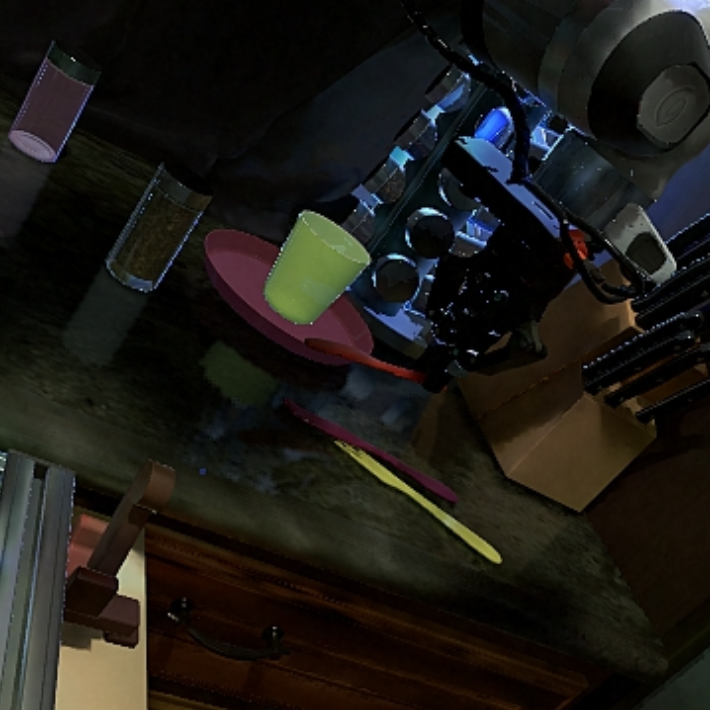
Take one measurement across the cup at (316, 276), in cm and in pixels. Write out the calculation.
Real span ≈ 6.7 cm
Edge pixels: (282, 245), (338, 296)
Span in pixels = √((338 - 282)² + (296 - 245)²) = 76 px
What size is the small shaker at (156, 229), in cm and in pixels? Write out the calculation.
Real span ≈ 7.7 cm
Edge pixels: (124, 282), (175, 199)
Span in pixels = √((175 - 124)² + (282 - 199)²) = 97 px
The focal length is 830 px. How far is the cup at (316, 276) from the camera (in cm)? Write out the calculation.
Depth = focal length · real span / span in pixels = 830 · 6.7 / 76 = 73.2 cm
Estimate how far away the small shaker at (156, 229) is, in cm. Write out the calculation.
Depth = focal length · real span / span in pixels = 830 · 7.7 / 97 = 65.9 cm
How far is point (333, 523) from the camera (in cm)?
55.4
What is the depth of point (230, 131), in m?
0.929
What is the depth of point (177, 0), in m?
0.894
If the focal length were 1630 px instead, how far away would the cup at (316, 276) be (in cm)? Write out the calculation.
Depth = focal length · real span / span in pixels = 1630 · 6.7 / 76 = 143.7 cm
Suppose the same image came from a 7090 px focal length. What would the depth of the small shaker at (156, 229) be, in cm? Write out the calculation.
Depth = focal length · real span / span in pixels = 7090 · 7.7 / 97 = 562.8 cm
